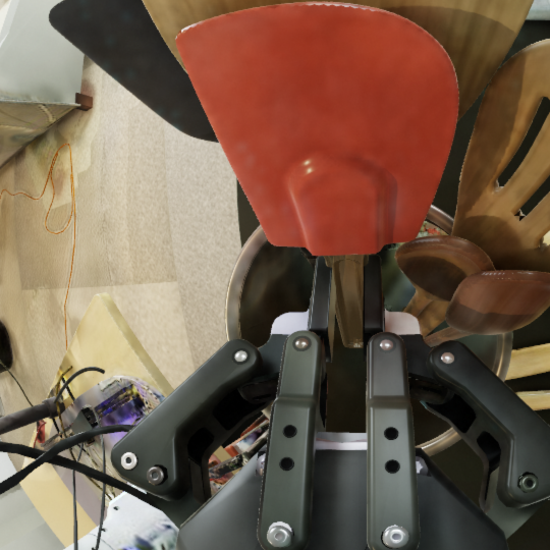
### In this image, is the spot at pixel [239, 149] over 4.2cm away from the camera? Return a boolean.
True

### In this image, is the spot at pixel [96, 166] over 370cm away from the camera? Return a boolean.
False

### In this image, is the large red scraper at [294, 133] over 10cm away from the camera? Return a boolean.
False

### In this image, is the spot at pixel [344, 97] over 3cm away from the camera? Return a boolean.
True

